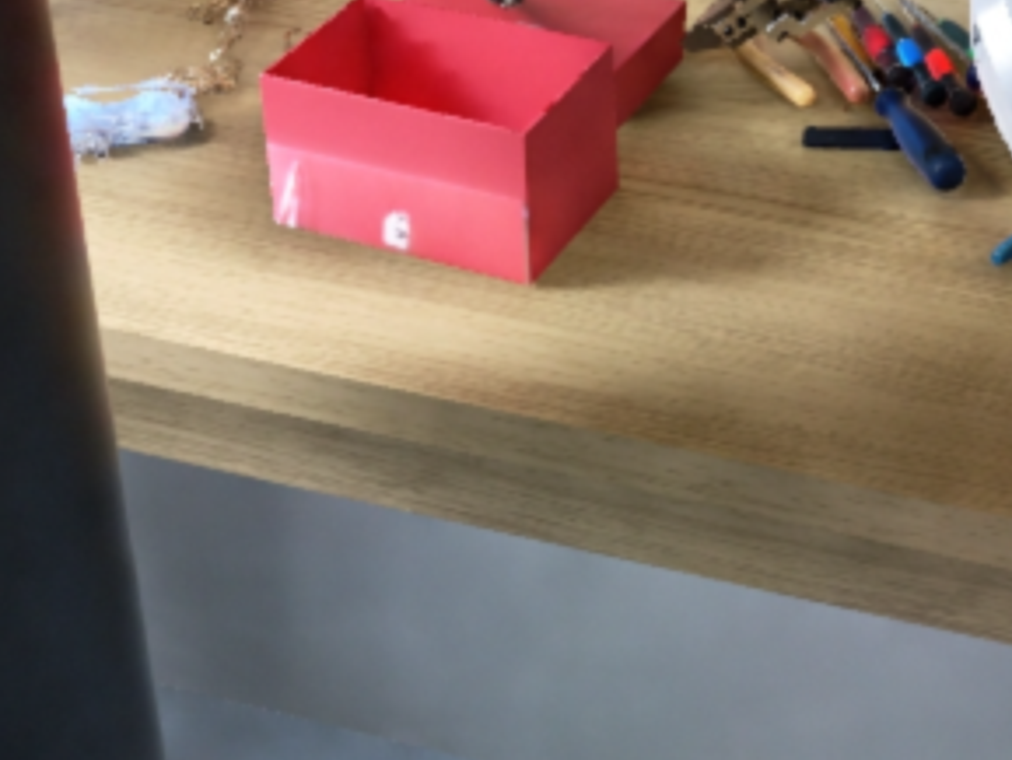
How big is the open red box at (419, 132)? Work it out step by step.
Real span: about 16.4 cm
Edge pixels: (262, 100), (619, 174)
Apparent span = sqrt((619 - 262)^2 + (174 - 100)^2) = 365 px
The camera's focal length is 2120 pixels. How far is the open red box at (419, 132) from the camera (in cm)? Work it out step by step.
Depth = focal length * real span / apparent span = 2120 * 16.4 / 365 = 95.3 cm
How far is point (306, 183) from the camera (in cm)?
93.4
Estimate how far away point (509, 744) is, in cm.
171.6
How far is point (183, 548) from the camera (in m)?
1.69
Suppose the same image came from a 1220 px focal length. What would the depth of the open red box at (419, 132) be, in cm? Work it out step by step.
Depth = focal length * real span / apparent span = 1220 * 16.4 / 365 = 54.8 cm
